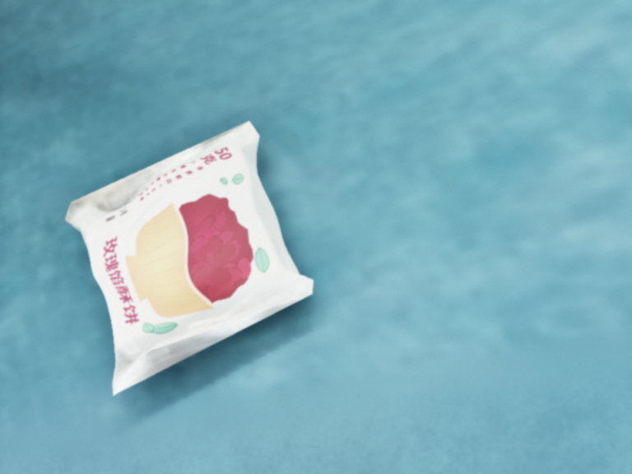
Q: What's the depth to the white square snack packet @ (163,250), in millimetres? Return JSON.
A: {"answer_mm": 520}
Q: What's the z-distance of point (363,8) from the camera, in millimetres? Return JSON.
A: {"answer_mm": 584}
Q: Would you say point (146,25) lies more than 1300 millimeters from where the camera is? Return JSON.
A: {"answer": false}
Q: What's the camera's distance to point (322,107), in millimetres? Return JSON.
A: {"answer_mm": 561}
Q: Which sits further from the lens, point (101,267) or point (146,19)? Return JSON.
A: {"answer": "point (146,19)"}
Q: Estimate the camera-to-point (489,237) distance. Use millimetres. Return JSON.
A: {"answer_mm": 494}
